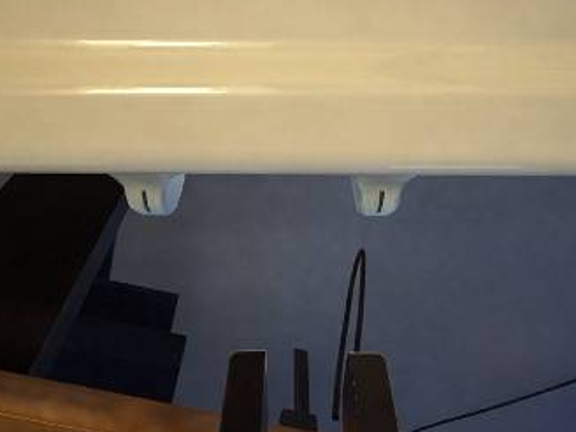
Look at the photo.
Query: How far is the spot at (x=288, y=157) to the spot at (x=211, y=218) in m? No need to be exact. Just the number.
Result: 1.1
Query: Has the spot at (x=568, y=350) got more than 2m of space between it and the camera? Yes or no?
Result: no
Query: Depth reading at the spot at (x=501, y=387) in m? No need to be exact. Just the number.
Result: 1.4
Query: How far away does the spot at (x=211, y=218) sit from the point where this was shot in m? No need to be exact. Just the number.
Result: 1.2
Query: What is the depth value of the spot at (x=287, y=192) in m? No need to be exact. Just the number.
Result: 1.2
Query: How far away from the viewer does the spot at (x=520, y=271) sit in m? No need to be exact. Just the number.
Result: 1.3
Query: Could you tell me how far apart the spot at (x=501, y=387) and the spot at (x=287, y=192) really are in m? No need to be exact. Just the number.
Result: 0.7
Query: Distance of the spot at (x=485, y=57) from camera < 0.062m? Yes or no?
Result: no
